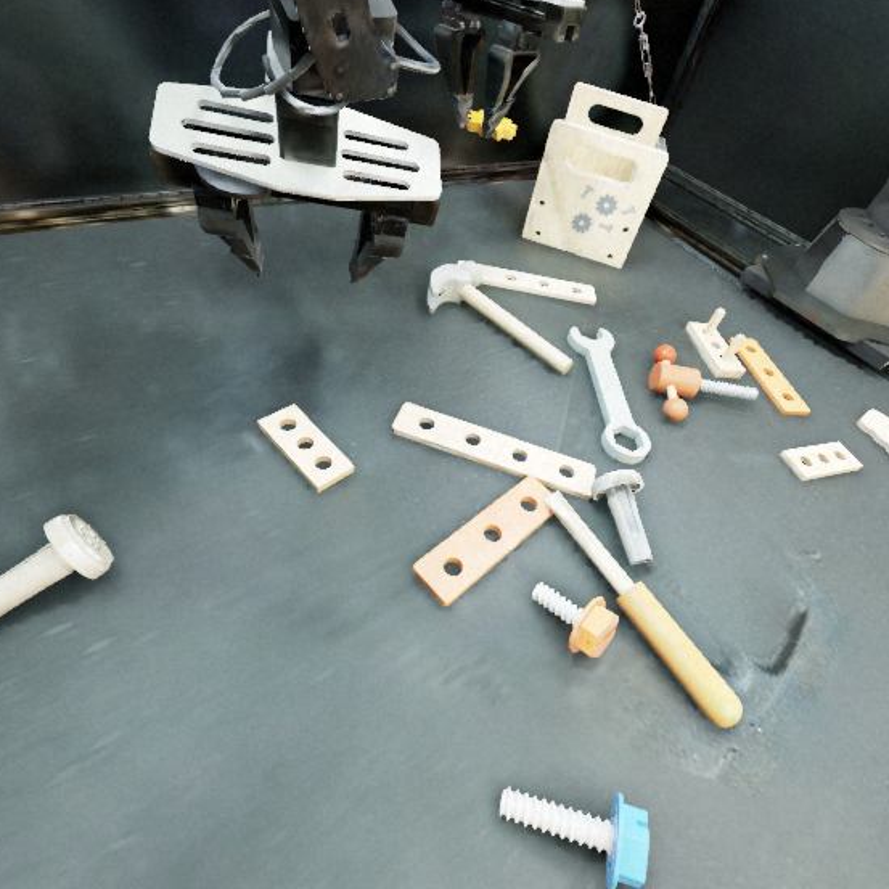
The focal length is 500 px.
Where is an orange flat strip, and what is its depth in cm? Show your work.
Location: (521, 521)
Edges: (471, 520), (503, 557)
Size in the image = √((503 - 471)² + (557 - 520)²) = 49 px
Real size ≈ 3.1 cm
Depth = focal length × real size / size in the image = 500 × 3.1 / 49 = 31.6 cm
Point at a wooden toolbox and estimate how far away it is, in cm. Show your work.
Location: (581, 188)
Edges: (543, 157), (653, 191)
Size in the image = √((653 - 543)² + (191 - 157)²) = 115 px
Real size ≈ 12.6 cm
Depth = focal length × real size / size in the image = 500 × 12.6 / 115 = 54.8 cm
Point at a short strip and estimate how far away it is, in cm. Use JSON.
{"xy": [290, 449], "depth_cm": 33.0}
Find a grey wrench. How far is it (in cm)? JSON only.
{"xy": [614, 413], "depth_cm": 41.1}
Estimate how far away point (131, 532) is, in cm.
27.9
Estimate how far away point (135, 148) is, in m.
0.46
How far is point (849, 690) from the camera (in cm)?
30.0
